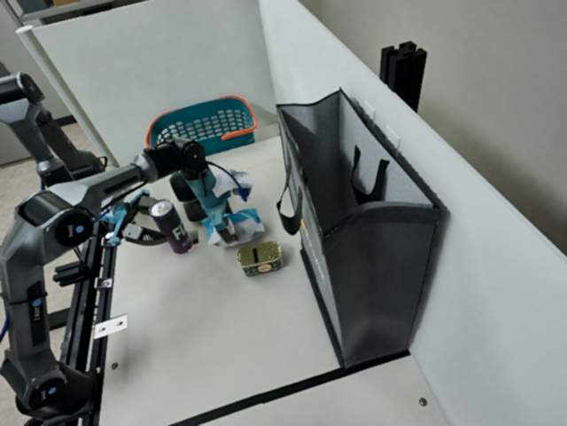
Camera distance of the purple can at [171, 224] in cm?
I'd say 78.1 centimetres.
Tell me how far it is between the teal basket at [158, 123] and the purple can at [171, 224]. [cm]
62.9 centimetres or so.
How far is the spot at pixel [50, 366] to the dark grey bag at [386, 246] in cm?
Just about 55.7 centimetres.
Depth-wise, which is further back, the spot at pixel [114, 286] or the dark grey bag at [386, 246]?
The spot at pixel [114, 286].
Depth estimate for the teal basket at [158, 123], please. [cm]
About 125.4 centimetres from the camera.
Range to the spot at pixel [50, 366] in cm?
Its depth is about 54.0 centimetres.
